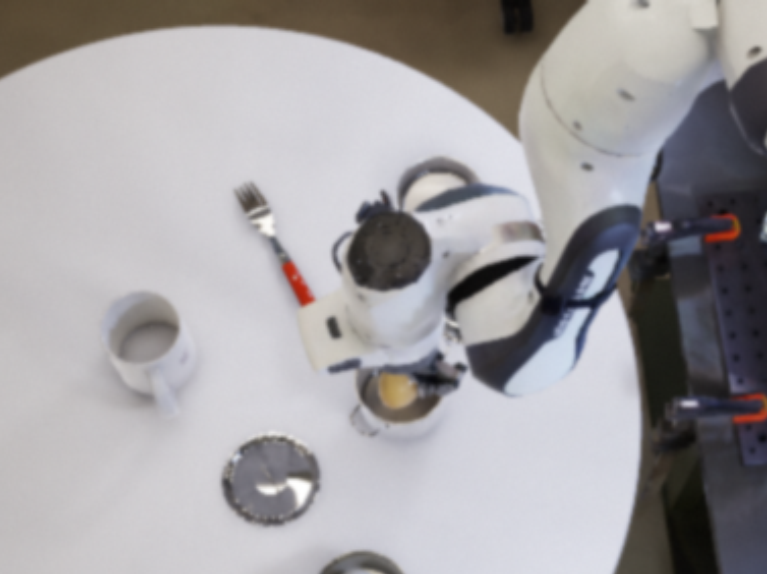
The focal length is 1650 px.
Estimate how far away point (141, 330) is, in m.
1.74
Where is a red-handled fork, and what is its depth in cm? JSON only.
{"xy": [304, 296], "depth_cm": 175.9}
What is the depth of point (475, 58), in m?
2.69
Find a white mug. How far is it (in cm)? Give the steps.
Pixel: (151, 336)
Endpoints: (120, 374), (187, 329)
Size in the image = sqrt((187 - 120)^2 + (374 - 329)^2) = 81 px
Physical size: about 8.2 cm
Distance = focal length * physical size / size in the image = 1650 * 8.2 / 81 = 167.0 cm
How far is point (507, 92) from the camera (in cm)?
268.1
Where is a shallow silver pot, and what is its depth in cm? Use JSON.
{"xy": [387, 570], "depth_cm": 168.7}
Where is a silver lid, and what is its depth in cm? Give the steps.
Pixel: (261, 483)
Endpoints: (236, 513), (304, 445)
Size in the image = sqrt((304 - 236)^2 + (513 - 445)^2) = 96 px
Physical size: about 9.9 cm
Distance = focal length * physical size / size in the image = 1650 * 9.9 / 96 = 170.2 cm
